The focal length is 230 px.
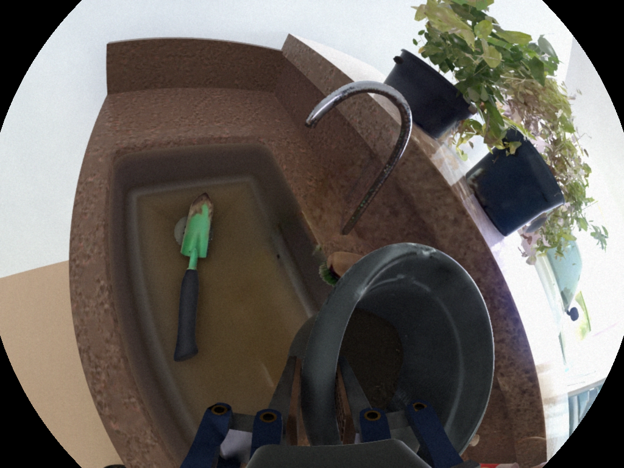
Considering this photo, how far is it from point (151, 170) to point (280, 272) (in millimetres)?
367

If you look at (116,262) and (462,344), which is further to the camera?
(116,262)

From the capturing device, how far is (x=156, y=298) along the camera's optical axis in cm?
32.2

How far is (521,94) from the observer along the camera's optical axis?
0.243 meters

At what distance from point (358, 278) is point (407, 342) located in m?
0.181

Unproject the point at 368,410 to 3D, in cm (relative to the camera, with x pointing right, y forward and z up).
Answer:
(2.0, 6.3, -6.4)

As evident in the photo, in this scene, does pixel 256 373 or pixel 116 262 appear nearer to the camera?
pixel 116 262

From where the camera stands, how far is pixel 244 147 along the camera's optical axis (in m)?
0.490

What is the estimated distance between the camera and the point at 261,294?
0.421 metres

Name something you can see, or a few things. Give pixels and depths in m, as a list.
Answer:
- dark blue pot [524, 190]: 0.238 m
- metal tap [390, 166]: 0.319 m
- green hand trowel [200, 212]: 0.432 m
- potted plant [445, 39]: 0.271 m

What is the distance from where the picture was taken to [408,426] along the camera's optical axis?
54 millimetres

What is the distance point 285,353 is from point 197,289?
19.7 centimetres

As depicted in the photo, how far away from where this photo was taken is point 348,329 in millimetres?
225

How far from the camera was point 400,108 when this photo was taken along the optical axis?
0.240 meters

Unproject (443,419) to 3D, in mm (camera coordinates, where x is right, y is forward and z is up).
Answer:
(125, 136, -176)

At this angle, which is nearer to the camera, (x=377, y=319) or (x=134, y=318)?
(x=377, y=319)

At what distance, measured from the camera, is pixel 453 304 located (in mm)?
191

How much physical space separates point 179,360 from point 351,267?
0.306 m
